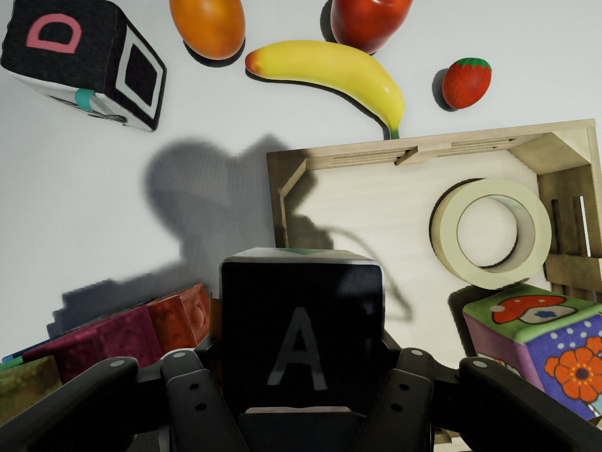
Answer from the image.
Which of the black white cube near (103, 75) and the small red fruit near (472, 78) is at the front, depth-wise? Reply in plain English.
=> It's the black white cube.
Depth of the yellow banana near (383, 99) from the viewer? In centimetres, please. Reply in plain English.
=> Roughly 23.1 cm from the viewpoint.
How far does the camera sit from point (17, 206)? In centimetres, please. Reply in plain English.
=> That's 26.3 cm.
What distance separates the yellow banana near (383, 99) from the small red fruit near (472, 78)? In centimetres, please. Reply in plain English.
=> Roughly 8.6 cm.
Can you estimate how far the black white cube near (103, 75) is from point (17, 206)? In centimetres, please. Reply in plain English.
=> Around 20.0 cm, point to point.
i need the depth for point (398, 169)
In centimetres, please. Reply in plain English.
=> It's 26.0 cm away.
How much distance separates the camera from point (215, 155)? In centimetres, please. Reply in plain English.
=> That's 26.5 cm.
